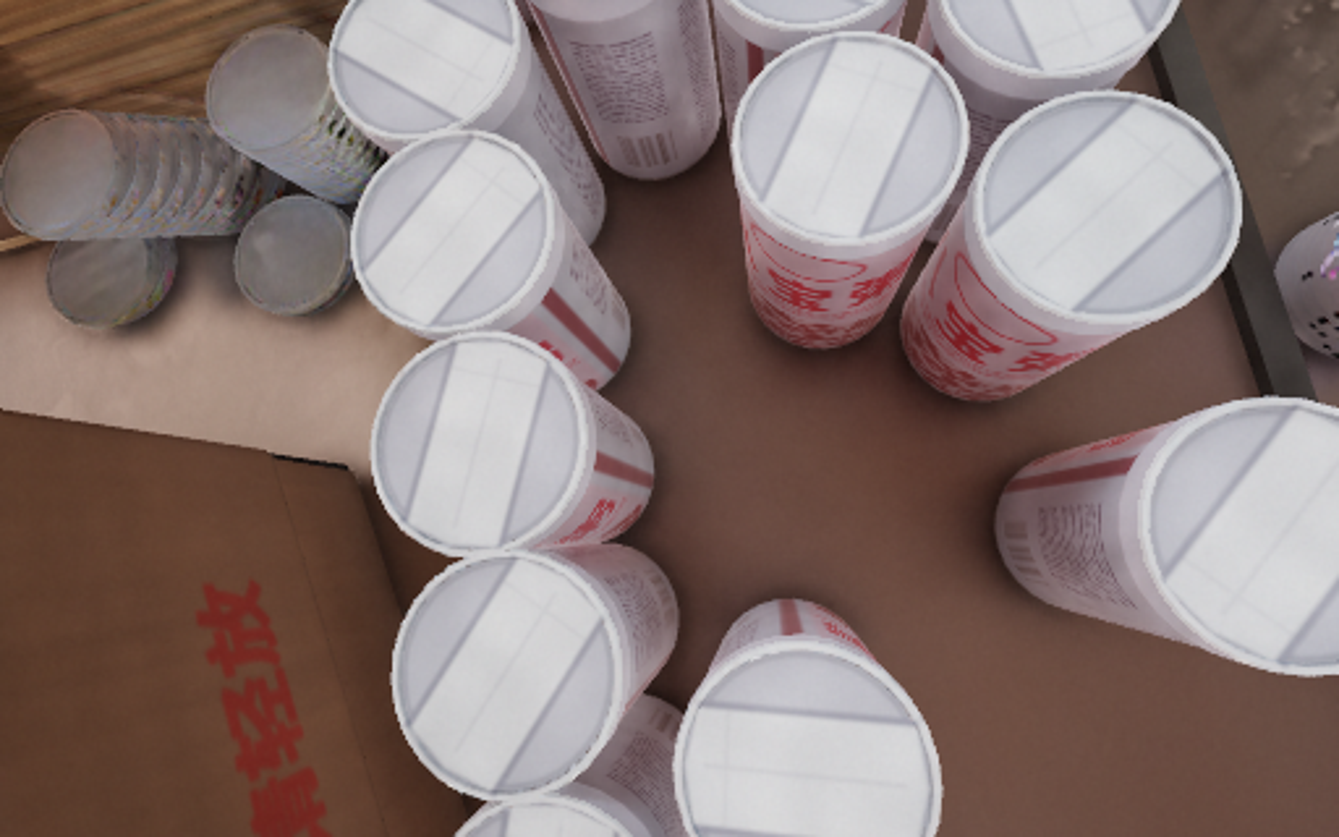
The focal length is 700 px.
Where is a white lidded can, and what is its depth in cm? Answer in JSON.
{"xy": [545, 655], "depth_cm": 18.8}
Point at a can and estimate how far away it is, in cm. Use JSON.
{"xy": [1256, 503], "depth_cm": 16.9}
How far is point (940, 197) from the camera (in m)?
0.190
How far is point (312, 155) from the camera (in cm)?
33.6
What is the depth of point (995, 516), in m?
0.289
